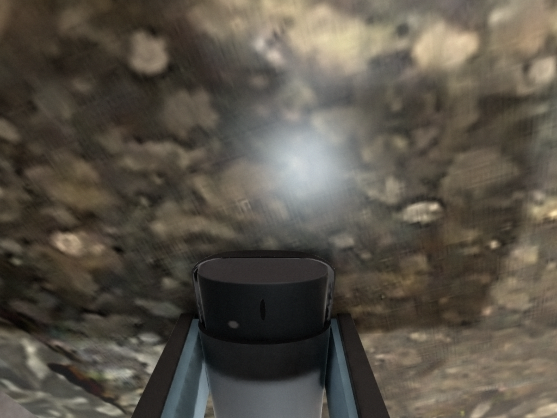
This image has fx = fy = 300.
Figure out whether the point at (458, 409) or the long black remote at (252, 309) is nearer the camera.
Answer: long black remote at (252, 309)
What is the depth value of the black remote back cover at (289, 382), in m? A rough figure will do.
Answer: 0.09
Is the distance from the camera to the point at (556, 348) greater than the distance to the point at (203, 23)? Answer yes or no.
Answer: yes
